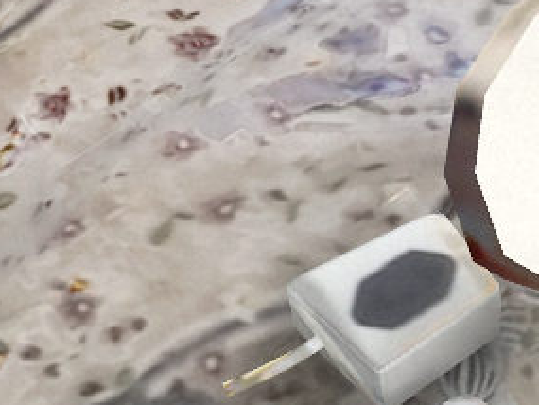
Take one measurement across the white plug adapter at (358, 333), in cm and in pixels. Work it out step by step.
Real size ≈ 4.6 cm
Edges: (312, 268), (405, 400)
Size in the image = sqrt((405 - 312)^2 + (400 - 268)^2) = 161 px
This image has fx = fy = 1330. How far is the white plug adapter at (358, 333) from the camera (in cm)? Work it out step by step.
Depth = focal length * real size / size in the image = 1330 * 4.6 / 161 = 38.0 cm
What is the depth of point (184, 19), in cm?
46.1
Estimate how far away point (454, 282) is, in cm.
36.5
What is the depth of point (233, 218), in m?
0.416
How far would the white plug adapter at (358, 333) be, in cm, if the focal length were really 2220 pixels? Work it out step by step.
Depth = focal length * real size / size in the image = 2220 * 4.6 / 161 = 63.4 cm
